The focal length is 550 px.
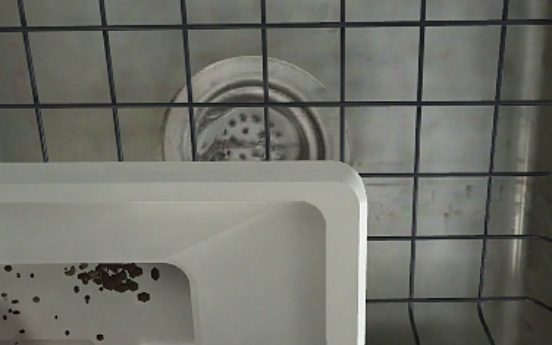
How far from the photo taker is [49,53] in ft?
1.050

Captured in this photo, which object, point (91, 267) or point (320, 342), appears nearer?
point (320, 342)

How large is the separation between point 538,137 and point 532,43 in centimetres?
5.2

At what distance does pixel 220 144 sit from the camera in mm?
351

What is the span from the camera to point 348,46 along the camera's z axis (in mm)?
306

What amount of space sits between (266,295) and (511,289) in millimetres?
294

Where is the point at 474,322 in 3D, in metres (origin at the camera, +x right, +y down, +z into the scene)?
(0.129, 0.097, 0.339)

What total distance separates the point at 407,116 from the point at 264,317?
9.66 inches

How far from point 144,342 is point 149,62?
217 mm

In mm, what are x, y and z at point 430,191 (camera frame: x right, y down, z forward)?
(93, 11, 322)

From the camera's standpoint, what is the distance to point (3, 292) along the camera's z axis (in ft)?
0.420

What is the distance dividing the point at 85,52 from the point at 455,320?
0.274 meters

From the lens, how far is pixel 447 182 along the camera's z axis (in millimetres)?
320

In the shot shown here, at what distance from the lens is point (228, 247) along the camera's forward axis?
84 millimetres

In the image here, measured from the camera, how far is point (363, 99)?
0.312 metres

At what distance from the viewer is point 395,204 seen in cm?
32.5

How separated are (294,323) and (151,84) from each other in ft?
0.838

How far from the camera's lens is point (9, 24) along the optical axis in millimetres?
318

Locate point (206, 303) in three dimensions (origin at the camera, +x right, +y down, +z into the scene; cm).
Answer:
(-1.1, 2.1, 8.8)
